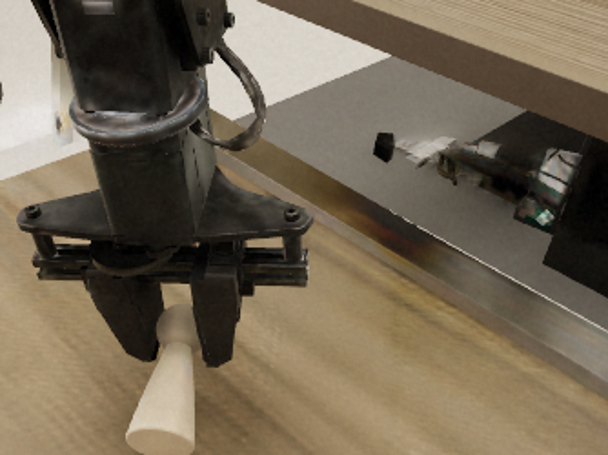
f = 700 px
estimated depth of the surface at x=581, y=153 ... 162cm
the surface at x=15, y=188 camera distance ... 40cm
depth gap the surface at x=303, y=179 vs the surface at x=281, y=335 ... 11cm
